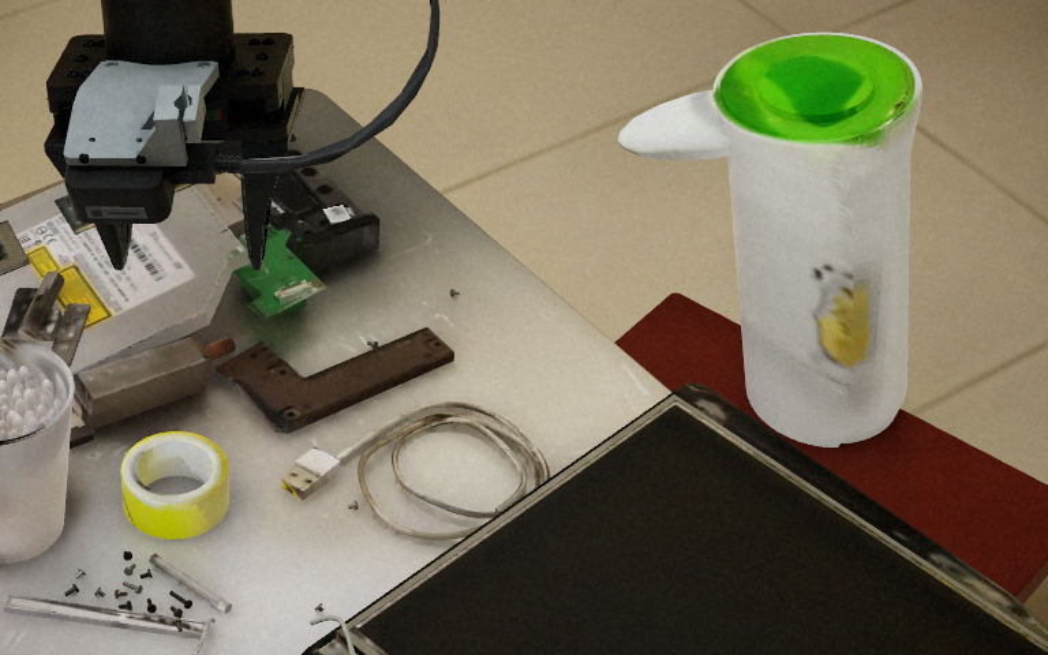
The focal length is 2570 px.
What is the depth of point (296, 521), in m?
1.182
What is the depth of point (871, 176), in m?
1.475
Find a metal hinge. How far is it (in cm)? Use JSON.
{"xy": [26, 314], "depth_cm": 123.8}
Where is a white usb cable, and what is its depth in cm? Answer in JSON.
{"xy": [322, 466], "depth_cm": 119.8}
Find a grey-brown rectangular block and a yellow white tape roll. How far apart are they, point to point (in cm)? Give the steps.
Grey-brown rectangular block: at (115, 400), depth: about 120.7 cm
Yellow white tape roll: at (208, 512), depth: about 116.5 cm
Offset in the image plane: about 6.9 cm
Depth offset = 120.7 - 116.5 = 4.2 cm
Straight-line distance = sqrt(offset in the image plane^2 + depth offset^2) = sqrt(6.9^2 + 4.2^2) = 8.1 cm
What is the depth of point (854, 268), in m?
1.513
